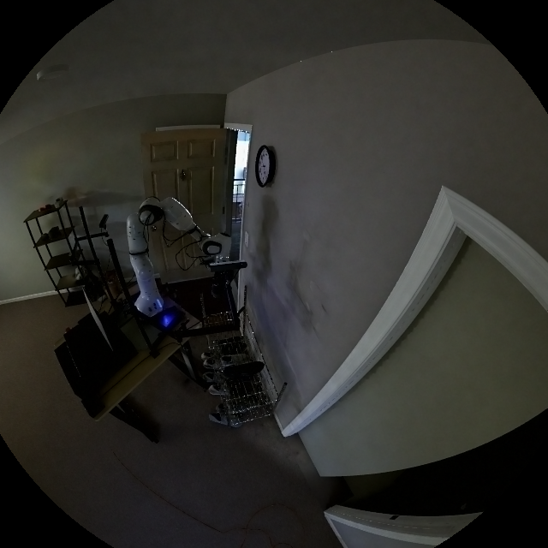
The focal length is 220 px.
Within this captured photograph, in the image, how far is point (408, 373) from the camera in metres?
0.609

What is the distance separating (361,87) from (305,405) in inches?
59.12

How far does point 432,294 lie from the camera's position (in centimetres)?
51.6

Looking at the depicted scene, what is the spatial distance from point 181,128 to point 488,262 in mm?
2703

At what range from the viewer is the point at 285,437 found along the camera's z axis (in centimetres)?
160.8

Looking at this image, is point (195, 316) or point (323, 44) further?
point (195, 316)

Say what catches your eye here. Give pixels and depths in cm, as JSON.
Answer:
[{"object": "shoe rack", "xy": [226, 411], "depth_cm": 120.6}, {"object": "small black box", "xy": [92, 402], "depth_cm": 69.6}, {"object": "wall clock", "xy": [264, 153], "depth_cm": 112.3}, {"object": "black electronics", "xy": [94, 351], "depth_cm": 83.6}, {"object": "black shoe", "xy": [238, 372], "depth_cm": 148.1}]

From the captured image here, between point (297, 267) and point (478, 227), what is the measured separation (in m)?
0.792

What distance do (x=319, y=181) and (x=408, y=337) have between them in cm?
63.4

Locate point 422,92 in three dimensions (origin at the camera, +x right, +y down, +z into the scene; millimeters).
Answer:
(340, -416, 291)

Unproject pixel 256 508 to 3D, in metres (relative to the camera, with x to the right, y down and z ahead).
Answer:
(-0.143, 1.907, 1.036)

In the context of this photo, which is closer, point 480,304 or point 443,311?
point 480,304

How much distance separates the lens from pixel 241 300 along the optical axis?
2256 millimetres

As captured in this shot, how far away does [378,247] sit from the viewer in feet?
1.810

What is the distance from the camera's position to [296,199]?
3.044 ft

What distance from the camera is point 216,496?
107.7 centimetres

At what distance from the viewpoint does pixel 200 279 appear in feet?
10.218

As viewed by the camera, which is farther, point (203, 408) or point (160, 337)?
point (203, 408)
